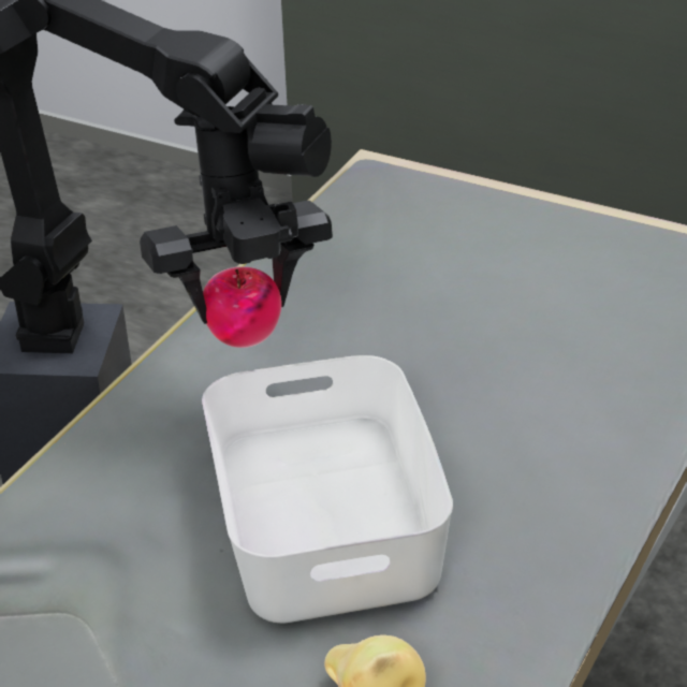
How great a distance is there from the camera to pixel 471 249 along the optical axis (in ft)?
5.982

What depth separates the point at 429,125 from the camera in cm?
299.2

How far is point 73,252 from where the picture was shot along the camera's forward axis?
1602 millimetres

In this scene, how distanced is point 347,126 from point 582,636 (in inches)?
76.07

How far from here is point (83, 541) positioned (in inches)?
56.37

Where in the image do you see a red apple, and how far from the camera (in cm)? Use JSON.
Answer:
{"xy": [258, 302], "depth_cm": 145.4}

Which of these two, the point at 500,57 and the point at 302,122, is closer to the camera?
the point at 302,122

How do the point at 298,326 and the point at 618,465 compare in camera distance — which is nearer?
the point at 618,465

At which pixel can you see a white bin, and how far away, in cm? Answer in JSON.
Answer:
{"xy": [377, 503], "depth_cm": 145.9}

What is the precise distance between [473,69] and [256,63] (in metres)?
0.608

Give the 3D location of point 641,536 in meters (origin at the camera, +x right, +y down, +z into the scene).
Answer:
(0.291, 0.188, 1.416)

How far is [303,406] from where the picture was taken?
1540mm

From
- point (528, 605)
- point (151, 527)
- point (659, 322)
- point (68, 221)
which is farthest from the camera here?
point (659, 322)

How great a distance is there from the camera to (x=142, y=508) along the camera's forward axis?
57.76 inches

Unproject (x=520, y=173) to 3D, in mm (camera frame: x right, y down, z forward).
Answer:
(360, -347, 2953)

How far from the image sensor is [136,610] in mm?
1358

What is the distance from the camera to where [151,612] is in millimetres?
1355

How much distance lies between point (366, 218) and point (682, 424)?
537 millimetres

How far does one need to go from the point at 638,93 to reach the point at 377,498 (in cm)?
150.2
